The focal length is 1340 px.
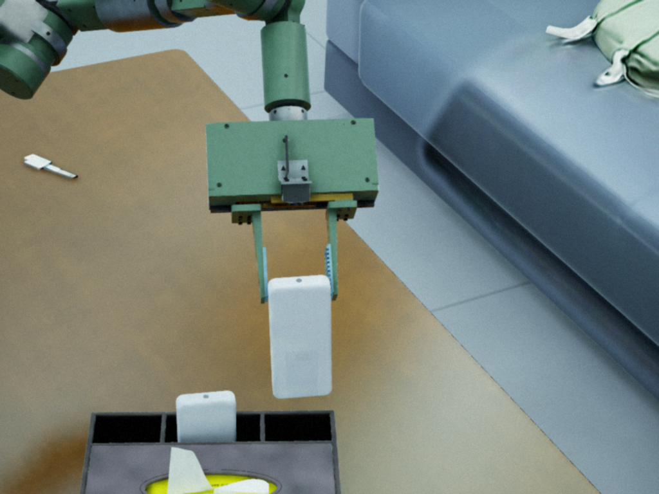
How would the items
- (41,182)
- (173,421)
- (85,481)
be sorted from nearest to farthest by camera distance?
(85,481)
(173,421)
(41,182)

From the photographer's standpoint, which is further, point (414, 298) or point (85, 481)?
point (414, 298)

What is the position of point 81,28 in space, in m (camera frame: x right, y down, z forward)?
(-0.270, -0.238, 1.457)

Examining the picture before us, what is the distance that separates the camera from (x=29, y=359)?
1495 mm

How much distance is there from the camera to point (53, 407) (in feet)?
4.689

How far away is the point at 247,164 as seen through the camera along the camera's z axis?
3.957 ft

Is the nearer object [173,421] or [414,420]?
[173,421]

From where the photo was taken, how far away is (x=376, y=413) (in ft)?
4.717

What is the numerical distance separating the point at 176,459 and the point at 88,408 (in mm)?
286

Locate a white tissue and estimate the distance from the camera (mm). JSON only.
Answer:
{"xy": [188, 475], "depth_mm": 1185}

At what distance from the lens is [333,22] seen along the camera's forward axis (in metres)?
2.761

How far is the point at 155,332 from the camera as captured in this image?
1542mm

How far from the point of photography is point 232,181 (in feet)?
3.939

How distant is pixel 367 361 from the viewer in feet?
4.955

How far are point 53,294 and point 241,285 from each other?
0.736 ft

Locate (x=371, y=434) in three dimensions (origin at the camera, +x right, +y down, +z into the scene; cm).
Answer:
(4.4, 19.8, 141.0)

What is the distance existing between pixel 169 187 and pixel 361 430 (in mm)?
538

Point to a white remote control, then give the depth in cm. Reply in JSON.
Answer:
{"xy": [291, 317], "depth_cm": 119.2}

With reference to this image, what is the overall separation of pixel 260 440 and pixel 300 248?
47.6 cm
